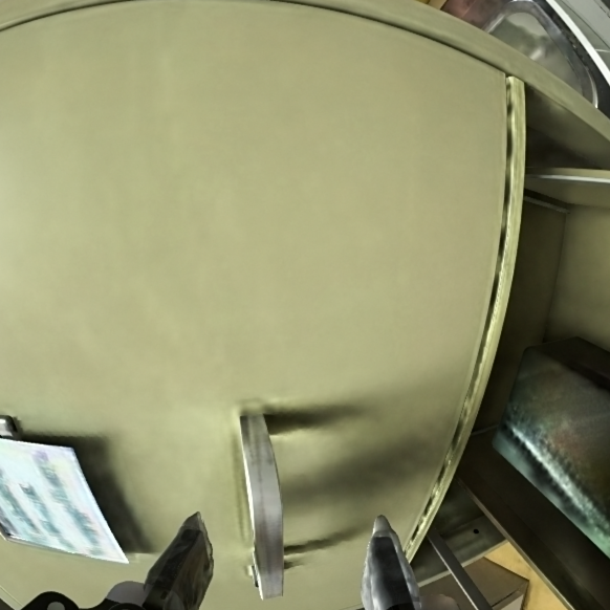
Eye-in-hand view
the point at (367, 237) → the paper note at (24, 492) length: 6 in
spatial distance the point at (258, 137) to the point at (231, 433): 4 in
distance from camera to the paper note at (24, 492): 3 in
the point at (363, 352)/the point at (341, 523) farther from lens: The point at (341, 523)
shallower of the point at (258, 137) and the point at (231, 433): The point at (258, 137)
the point at (69, 582) z-depth: 4 in
